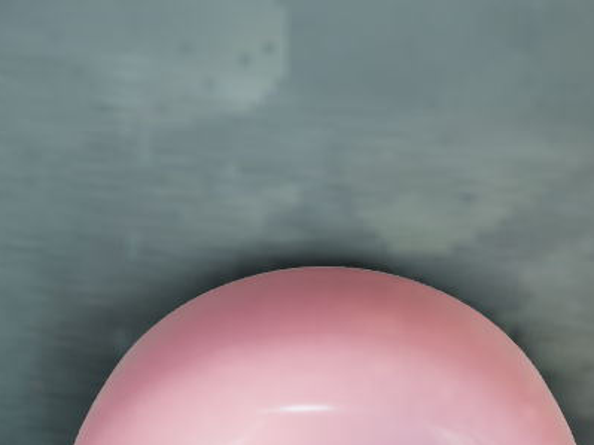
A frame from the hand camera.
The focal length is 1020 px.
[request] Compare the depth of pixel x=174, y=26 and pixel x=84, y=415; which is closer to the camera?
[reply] pixel x=174, y=26
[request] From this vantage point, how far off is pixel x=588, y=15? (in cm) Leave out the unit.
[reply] 10.3
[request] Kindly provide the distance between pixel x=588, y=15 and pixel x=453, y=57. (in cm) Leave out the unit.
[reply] 1.4
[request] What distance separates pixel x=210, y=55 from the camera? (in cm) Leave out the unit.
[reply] 10.6
